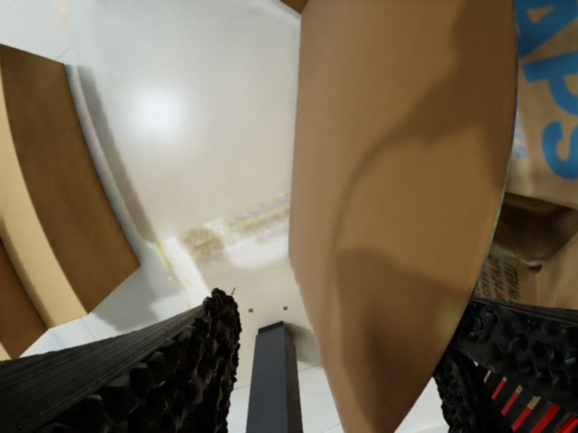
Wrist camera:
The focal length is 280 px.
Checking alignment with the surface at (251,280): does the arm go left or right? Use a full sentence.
To line up with the surface at (251,280), the gripper must shift left.
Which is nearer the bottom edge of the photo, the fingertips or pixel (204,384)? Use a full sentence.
Pixel (204,384) is nearer the bottom of the photo than the fingertips.
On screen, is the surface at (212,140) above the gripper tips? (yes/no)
Yes.
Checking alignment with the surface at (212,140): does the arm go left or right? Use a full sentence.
To line up with the surface at (212,140), the gripper must shift left.
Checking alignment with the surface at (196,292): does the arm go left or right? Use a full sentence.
To line up with the surface at (196,292), the gripper must shift left.
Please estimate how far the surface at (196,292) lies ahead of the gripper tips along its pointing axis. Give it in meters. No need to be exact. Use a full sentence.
Depth-wise, along the approach, the surface at (196,292) lies in front of the fingers by 0.26 m.
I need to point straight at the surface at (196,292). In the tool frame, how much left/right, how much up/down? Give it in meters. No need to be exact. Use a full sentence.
The in-plane displacement from the gripper axis to the surface at (196,292) amounts to 0.14 m to the left and 0.16 m down.
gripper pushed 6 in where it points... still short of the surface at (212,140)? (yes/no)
yes
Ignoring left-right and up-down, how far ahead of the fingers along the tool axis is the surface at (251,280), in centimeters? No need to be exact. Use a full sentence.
The remaining forward travel before the fingers are even with the surface at (251,280) is 26 cm.
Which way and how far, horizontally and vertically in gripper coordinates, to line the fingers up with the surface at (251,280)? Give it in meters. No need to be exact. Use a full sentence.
The in-plane displacement from the gripper axis to the surface at (251,280) amounts to 0.06 m to the left and 0.13 m down.
